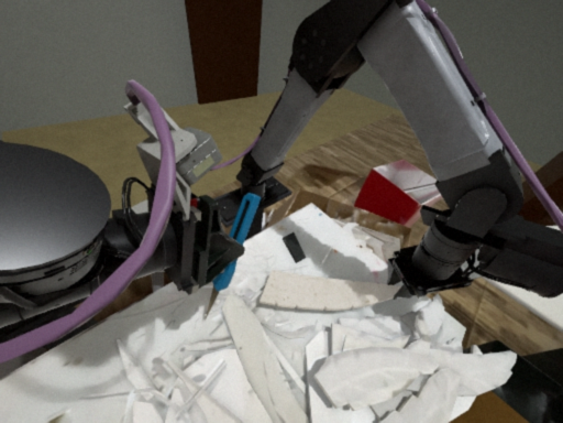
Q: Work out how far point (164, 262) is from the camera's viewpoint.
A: 184 mm.
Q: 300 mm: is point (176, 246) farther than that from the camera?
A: No.
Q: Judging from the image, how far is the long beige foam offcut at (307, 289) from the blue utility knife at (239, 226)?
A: 192 mm.
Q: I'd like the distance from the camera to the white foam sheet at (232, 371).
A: 295 mm.
